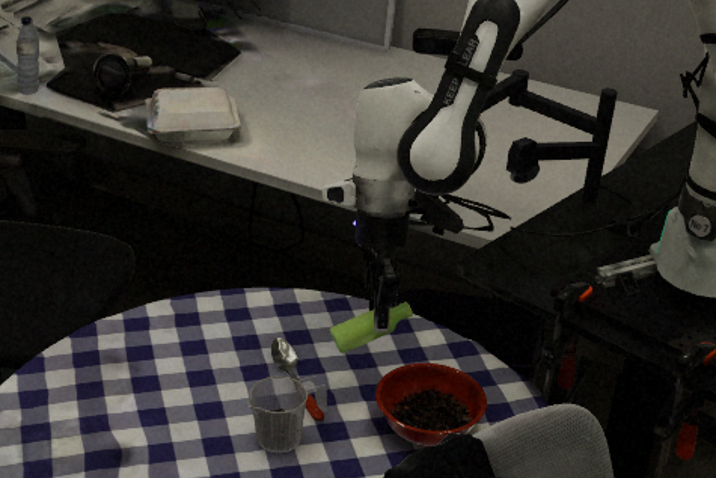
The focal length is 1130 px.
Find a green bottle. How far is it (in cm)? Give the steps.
Pixel: (362, 327)
Edges: (334, 341), (411, 308)
Size in pixels = sqrt((411 - 334)^2 + (341 - 308)^2) = 84 px
Actual size ≈ 12.1 cm
Depth = focal length * actual size / size in pixels = 1130 * 12.1 / 84 = 162.8 cm
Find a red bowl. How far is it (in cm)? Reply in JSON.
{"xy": [442, 376], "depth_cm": 173.9}
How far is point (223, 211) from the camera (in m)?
3.530
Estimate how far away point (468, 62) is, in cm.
139.2
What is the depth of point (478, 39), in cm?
138.6
